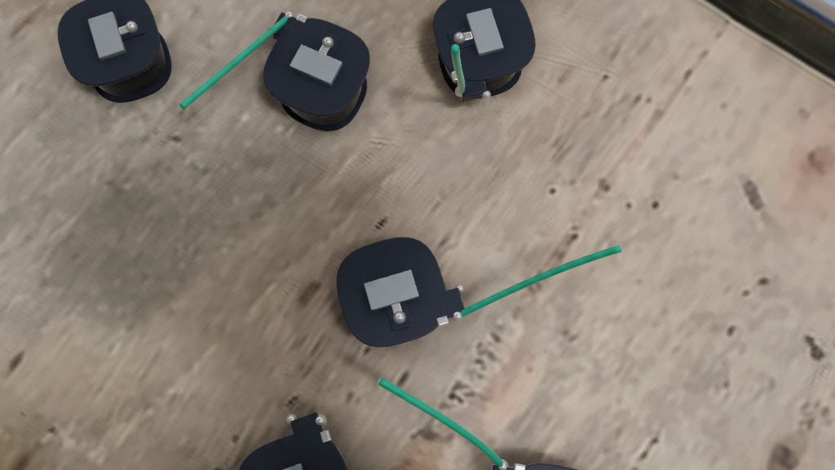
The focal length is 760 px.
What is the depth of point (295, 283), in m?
0.273
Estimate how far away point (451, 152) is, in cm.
28.4
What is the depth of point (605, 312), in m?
0.270
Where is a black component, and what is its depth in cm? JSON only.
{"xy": [129, 50], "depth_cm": 27.1}
